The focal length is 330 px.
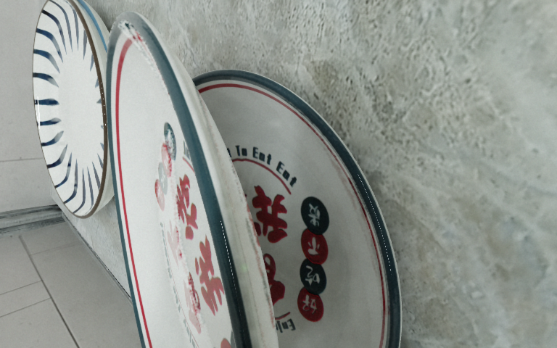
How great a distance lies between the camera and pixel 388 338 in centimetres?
12.4

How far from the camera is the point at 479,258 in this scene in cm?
12.2

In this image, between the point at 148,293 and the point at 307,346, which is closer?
the point at 307,346

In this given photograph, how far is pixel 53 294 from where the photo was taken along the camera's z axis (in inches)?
16.35

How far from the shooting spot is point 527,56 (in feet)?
0.345

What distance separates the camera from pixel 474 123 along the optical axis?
11.7 cm

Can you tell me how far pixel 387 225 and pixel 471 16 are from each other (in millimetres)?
84

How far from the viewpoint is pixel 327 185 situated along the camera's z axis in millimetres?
150

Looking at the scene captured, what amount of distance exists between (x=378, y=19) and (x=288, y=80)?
52mm

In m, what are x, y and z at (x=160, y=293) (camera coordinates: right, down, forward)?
(-0.073, 0.075, 0.208)

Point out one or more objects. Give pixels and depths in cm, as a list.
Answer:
- white patterned plate (178, 229): 16.5 cm

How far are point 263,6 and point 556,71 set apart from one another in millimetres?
131

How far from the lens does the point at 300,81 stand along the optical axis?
16.5 cm

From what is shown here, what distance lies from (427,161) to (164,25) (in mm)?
204

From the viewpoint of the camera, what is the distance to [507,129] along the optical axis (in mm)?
111

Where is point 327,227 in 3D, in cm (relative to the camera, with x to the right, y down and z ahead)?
(2.3, 2.5, 15.8)

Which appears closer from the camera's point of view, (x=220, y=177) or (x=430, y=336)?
(x=220, y=177)

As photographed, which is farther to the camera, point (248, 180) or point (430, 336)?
point (248, 180)
